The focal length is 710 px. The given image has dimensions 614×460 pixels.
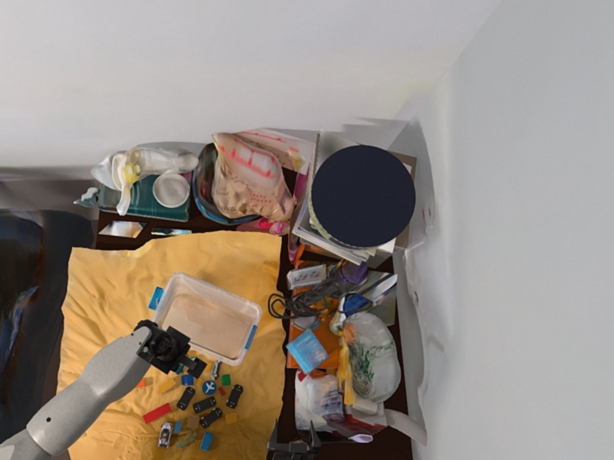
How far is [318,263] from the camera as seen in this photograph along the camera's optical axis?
2.048 m

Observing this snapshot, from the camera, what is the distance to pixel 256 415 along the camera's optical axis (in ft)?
6.584

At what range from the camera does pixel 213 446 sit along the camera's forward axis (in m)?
1.973

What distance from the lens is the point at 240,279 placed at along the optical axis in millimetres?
2073

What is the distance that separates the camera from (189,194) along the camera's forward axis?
6.703 ft

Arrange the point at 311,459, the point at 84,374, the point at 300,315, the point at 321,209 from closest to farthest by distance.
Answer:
the point at 84,374 < the point at 321,209 < the point at 311,459 < the point at 300,315

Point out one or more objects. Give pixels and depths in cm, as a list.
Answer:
- white storage box (224, 335): 203.7 cm
- bagged greens (384, 369): 186.6 cm
- round tin (358, 179): 174.6 cm

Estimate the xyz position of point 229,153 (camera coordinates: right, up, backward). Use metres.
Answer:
(-0.212, 0.208, -1.938)

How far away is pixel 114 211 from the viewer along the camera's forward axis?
2010 millimetres

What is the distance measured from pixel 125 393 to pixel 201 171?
0.674 m

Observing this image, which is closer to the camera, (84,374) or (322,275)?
(84,374)

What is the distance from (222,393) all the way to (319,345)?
0.310 m

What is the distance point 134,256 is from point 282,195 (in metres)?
0.460

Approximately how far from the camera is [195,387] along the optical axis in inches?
78.79

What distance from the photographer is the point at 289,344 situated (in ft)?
6.309

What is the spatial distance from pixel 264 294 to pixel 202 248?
0.223 m

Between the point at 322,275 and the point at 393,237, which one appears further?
the point at 322,275

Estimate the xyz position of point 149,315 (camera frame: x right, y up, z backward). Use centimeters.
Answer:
(-44.8, -24.5, -202.4)
